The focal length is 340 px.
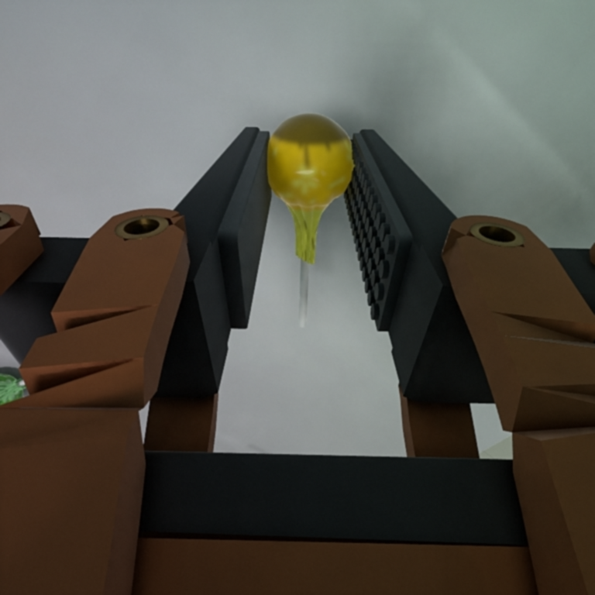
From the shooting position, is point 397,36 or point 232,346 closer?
point 397,36

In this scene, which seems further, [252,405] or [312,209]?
[252,405]

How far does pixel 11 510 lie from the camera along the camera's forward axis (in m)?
0.017

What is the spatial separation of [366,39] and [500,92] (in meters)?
0.061

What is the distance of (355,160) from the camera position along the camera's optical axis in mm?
88

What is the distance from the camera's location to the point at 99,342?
2.6 centimetres

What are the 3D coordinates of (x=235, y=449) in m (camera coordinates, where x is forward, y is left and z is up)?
(0.261, 0.047, -0.117)

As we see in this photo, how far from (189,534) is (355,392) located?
8.64 inches

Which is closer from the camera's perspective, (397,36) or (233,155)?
(233,155)

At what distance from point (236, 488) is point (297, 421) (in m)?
0.235

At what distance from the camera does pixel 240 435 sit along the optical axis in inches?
9.95

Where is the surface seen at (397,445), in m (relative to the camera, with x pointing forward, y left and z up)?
(0.256, -0.076, -0.111)

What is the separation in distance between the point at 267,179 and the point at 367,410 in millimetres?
190

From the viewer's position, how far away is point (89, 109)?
14.9 cm

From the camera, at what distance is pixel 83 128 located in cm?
15.3

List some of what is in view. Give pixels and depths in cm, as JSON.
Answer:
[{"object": "yellow round lollipop", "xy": [295, 154], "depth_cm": 8.8}]

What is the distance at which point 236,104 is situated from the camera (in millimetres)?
147

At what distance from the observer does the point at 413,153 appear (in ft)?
0.510
